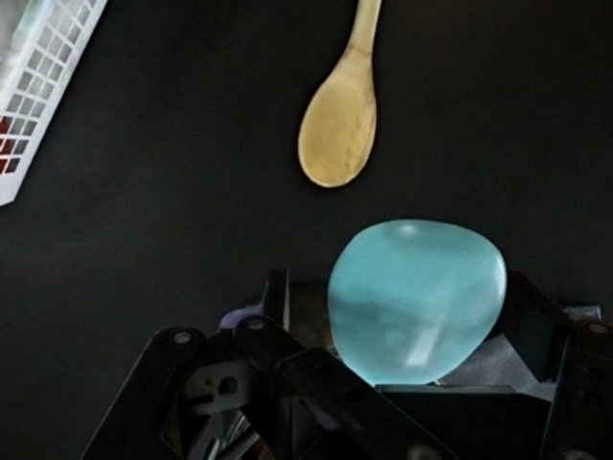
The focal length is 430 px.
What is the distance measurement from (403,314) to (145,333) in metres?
0.28

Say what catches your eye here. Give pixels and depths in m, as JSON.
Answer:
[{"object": "blue spoon", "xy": [421, 291], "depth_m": 0.127}, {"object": "wooden spoon", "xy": [322, 148], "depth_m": 0.357}]

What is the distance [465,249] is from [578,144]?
1.244ft

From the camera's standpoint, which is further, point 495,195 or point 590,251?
point 590,251

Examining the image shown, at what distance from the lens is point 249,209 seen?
0.36 meters

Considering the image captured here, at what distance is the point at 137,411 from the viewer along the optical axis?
8.4 centimetres

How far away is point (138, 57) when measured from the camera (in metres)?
0.33

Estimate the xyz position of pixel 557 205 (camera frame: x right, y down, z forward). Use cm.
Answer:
(24.7, -2.4, 42.2)

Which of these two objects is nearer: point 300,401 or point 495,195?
point 300,401

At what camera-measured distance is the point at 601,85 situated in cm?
41.4

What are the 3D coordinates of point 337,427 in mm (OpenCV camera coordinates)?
(6, 35, 77)

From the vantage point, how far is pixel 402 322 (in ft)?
0.43

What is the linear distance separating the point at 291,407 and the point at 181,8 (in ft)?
1.07

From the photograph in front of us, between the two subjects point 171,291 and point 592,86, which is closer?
point 171,291

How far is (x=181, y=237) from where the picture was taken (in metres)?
0.35

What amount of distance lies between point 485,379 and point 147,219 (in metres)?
0.34

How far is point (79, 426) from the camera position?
0.35 meters

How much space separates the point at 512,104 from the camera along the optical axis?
1.302ft
